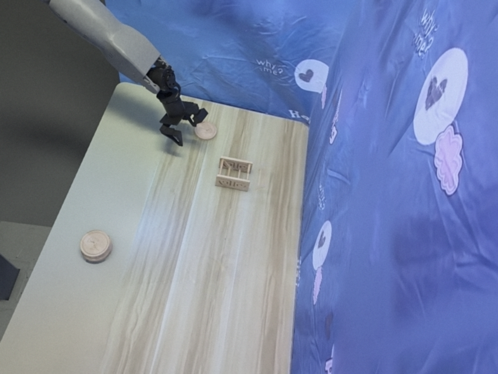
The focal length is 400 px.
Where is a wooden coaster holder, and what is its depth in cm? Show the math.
Position in the image: (227, 162)
Opposite edges: (231, 188), (237, 158)
Span in the image = √((237 - 231)² + (188 - 158)²) = 31 px
Real span ≈ 9.8 cm
Distance = focal length × real span / span in the image = 400 × 9.8 / 31 = 126.5 cm
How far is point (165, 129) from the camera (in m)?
1.202
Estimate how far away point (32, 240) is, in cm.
160.7
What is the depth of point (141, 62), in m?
1.053
